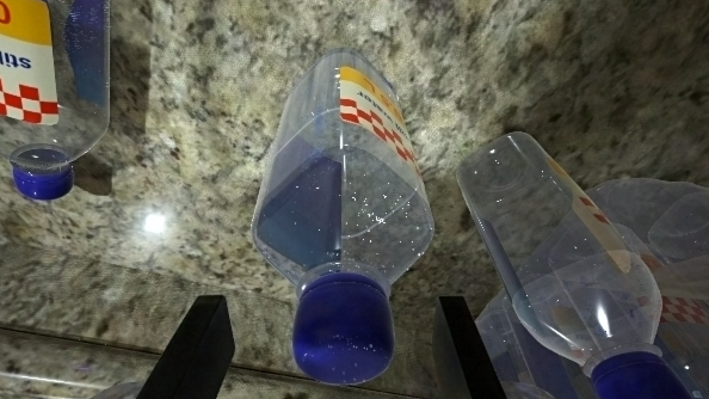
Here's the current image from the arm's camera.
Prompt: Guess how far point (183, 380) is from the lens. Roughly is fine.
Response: 0.07 metres.

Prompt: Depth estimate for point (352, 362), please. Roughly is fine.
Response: 0.10 metres.

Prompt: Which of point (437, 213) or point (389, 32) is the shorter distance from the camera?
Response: Point (389, 32).

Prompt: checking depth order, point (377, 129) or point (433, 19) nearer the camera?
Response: Point (377, 129).

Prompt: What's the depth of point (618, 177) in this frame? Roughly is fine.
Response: 0.29 metres.

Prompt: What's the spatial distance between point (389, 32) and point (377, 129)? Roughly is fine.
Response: 0.10 metres.

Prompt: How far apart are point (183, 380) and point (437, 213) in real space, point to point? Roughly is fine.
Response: 0.26 metres.

